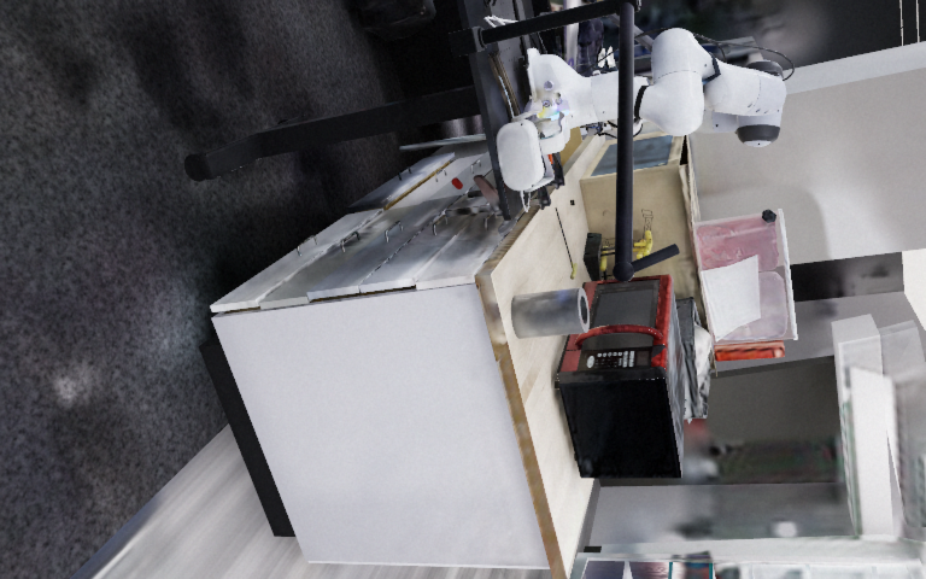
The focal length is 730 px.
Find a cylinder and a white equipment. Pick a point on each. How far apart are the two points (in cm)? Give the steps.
Cylinder: at (551, 304), depth ≈ 159.2 cm
White equipment: at (526, 128), depth ≈ 157.9 cm
Difference in the image plane ≈ 38.5 cm
Depth difference = 159.2 - 157.9 = 1.3 cm
Total distance = √(difference in the image plane² + depth difference²) = √(38.5² + 1.3²) = 38.5 cm
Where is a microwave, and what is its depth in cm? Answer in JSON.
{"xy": [601, 404], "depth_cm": 182.4}
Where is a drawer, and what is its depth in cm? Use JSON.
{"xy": [392, 238], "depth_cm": 202.9}
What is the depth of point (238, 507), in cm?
199.2
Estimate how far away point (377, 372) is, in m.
1.757
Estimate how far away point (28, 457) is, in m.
1.446
